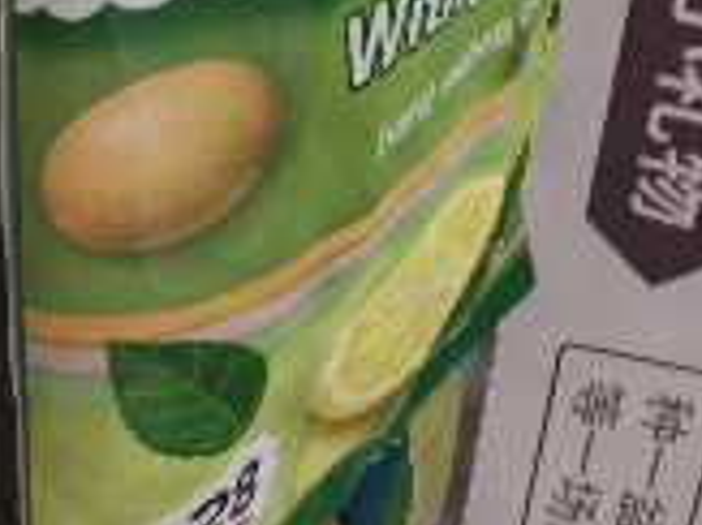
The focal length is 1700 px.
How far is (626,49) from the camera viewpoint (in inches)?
13.09

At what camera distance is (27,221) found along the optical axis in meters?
0.159

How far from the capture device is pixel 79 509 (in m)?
0.180

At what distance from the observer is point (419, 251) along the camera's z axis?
8.25 inches

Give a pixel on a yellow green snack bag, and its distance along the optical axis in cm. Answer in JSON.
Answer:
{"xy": [251, 66], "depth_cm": 15.6}

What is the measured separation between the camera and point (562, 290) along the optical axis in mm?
363

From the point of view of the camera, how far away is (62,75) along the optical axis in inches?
5.84

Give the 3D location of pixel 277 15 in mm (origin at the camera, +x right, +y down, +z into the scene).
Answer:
(-7, -22, 154)

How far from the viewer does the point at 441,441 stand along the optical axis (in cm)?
30.0

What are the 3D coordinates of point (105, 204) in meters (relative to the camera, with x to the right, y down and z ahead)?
(-0.023, -0.005, 0.158)

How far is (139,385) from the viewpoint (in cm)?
17.3
